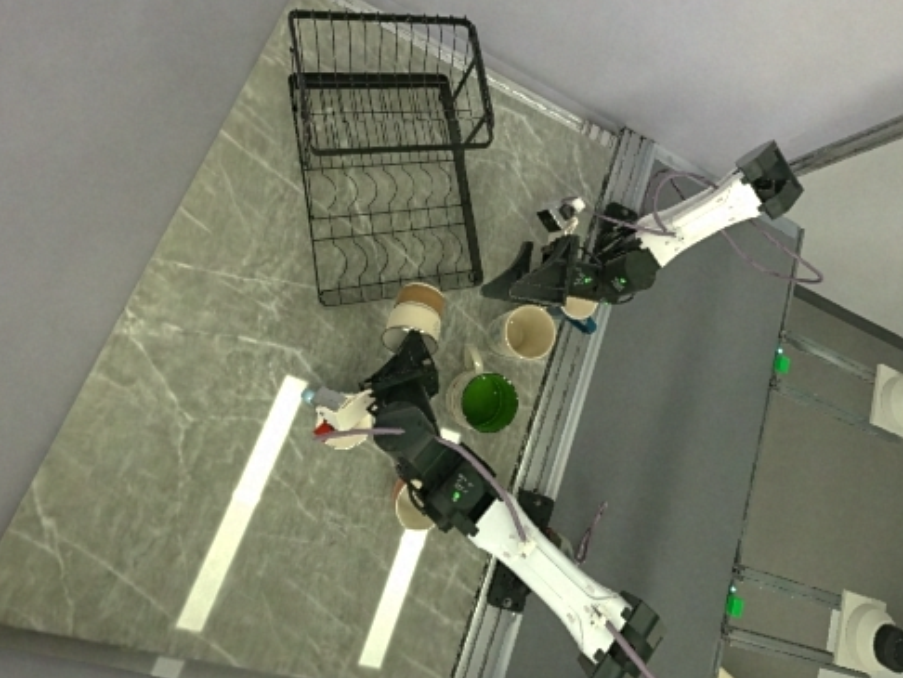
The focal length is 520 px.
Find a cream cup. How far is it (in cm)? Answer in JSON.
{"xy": [428, 303], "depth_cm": 71.1}
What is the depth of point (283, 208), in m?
0.90
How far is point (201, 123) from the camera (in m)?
0.81
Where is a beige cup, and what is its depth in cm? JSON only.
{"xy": [521, 324], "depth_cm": 100.0}
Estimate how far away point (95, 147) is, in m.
0.58
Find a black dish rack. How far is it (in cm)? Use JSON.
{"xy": [444, 93], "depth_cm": 98.8}
